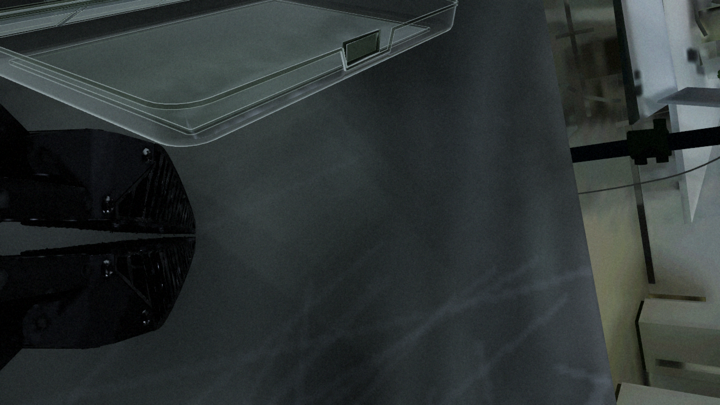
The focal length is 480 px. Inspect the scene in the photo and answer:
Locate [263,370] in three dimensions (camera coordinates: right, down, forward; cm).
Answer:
(-6.2, 10.9, 30.8)

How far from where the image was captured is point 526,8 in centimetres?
70.3

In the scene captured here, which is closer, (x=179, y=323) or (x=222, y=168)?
(x=179, y=323)

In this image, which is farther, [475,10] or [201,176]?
[475,10]

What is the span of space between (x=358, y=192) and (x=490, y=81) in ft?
0.97

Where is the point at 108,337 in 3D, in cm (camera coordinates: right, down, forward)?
(-6.6, 3.5, 12.5)

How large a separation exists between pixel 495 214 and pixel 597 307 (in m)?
0.45

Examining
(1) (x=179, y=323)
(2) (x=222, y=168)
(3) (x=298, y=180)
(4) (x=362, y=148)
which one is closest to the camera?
(1) (x=179, y=323)

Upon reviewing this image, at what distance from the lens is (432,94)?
487 mm

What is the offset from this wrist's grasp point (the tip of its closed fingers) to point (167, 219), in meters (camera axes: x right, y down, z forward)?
(0.008, -0.008, -0.039)

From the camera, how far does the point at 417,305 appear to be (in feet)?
1.46

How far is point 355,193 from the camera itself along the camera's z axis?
0.39m

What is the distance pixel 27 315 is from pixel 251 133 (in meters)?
0.22

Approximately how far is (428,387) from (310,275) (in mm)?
188

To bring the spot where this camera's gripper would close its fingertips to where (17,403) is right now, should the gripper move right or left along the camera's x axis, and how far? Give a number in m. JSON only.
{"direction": "left", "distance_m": 0.077}

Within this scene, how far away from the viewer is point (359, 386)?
376mm

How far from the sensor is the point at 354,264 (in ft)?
1.25

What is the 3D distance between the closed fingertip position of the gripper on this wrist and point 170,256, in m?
0.04

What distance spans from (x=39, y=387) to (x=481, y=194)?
0.45 meters

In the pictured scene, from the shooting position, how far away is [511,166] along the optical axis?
2.054ft

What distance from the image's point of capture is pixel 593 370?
2.751 ft

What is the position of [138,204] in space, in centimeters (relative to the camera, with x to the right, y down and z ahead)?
(-6.7, 0.1, 14.3)

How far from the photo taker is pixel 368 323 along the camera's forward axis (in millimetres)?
389

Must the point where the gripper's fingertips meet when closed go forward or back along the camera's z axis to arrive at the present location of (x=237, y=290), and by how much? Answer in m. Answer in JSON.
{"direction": "forward", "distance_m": 0.099}

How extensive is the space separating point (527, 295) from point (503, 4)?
15.37 inches

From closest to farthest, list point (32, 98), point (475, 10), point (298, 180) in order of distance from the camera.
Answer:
point (32, 98) → point (298, 180) → point (475, 10)

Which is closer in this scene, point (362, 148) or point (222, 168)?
point (222, 168)
